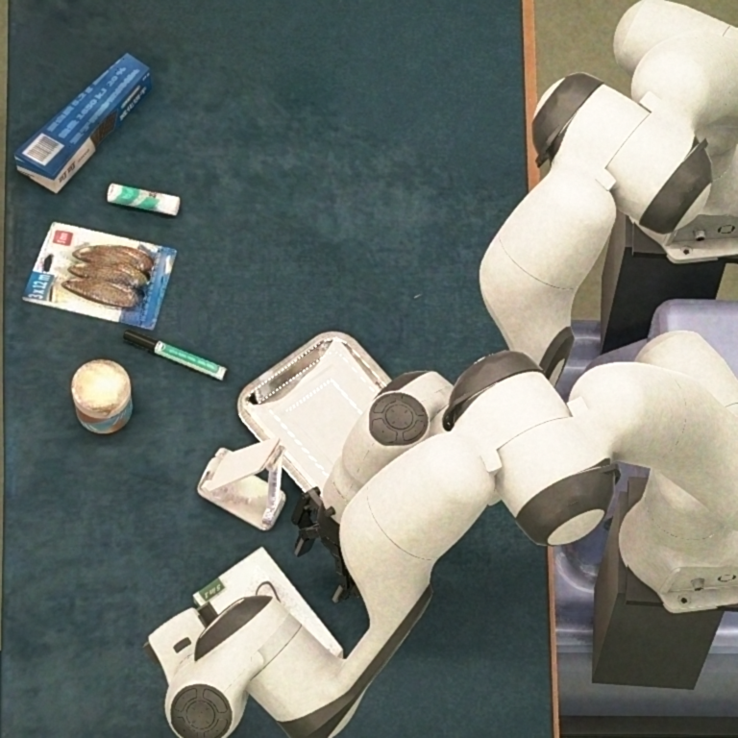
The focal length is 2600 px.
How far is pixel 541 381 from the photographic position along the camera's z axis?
2752 mm

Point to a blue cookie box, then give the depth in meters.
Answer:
[100,106], 3.514 meters

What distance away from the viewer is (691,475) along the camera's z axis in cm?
289.3

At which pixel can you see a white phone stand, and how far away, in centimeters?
(253,505), 330.6 centimeters

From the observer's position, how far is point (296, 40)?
3630 mm

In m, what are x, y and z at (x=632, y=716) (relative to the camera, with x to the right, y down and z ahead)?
(0.383, 0.504, 3.780)

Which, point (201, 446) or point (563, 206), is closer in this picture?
point (563, 206)

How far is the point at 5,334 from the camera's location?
11.200 ft

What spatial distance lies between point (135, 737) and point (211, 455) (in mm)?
387

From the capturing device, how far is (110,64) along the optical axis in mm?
3605

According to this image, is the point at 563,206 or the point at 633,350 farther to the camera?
the point at 633,350

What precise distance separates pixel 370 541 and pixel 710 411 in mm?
418

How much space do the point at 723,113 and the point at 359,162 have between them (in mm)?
635

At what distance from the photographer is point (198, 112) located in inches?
140.68

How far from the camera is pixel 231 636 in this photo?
9.367 feet

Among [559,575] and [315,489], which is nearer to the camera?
[315,489]

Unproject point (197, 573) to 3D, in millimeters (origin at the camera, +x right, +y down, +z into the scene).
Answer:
(-215, 256, 3268)

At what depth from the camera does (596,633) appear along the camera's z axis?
354.7 cm

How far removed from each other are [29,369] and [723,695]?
1.097 m
